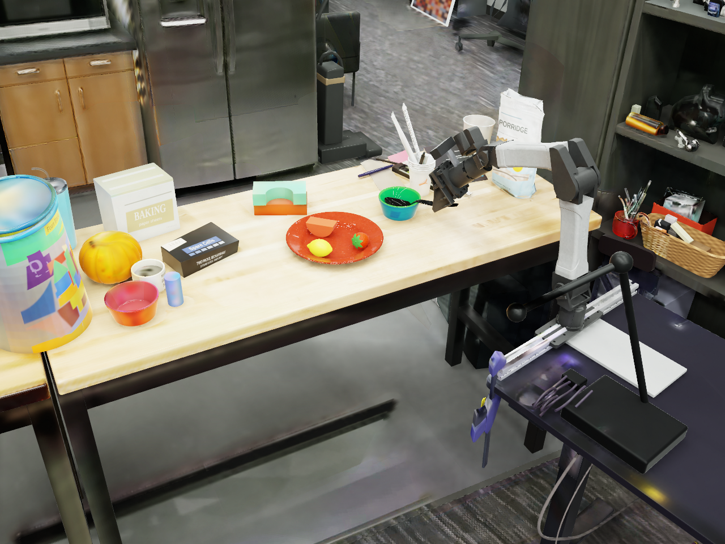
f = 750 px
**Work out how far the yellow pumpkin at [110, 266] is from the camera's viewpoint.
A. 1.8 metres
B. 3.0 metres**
A

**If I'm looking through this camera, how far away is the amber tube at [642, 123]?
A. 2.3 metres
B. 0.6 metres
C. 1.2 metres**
A

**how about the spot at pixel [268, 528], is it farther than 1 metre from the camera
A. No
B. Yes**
B

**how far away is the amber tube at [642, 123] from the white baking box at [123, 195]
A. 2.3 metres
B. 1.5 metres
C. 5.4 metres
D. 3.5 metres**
B

